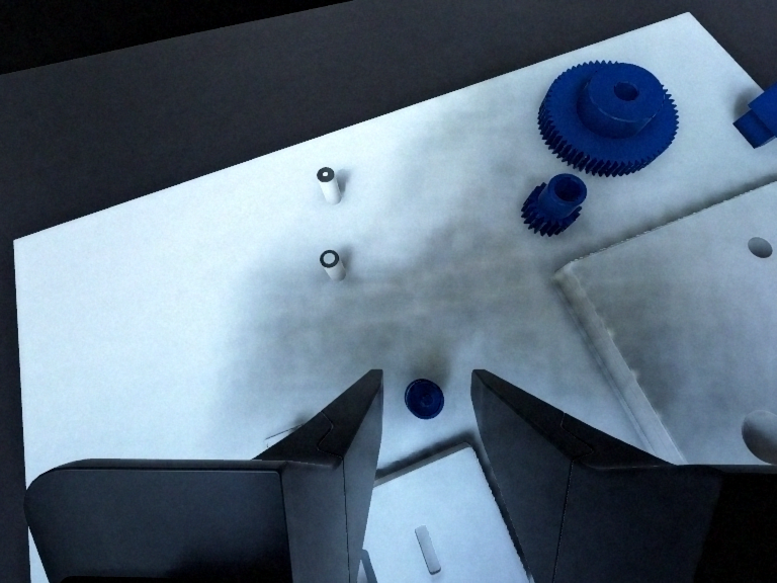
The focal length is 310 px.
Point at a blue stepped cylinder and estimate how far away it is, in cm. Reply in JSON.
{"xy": [426, 399], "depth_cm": 10.6}
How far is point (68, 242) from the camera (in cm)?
15.2
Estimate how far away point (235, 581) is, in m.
0.04
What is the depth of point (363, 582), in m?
0.11
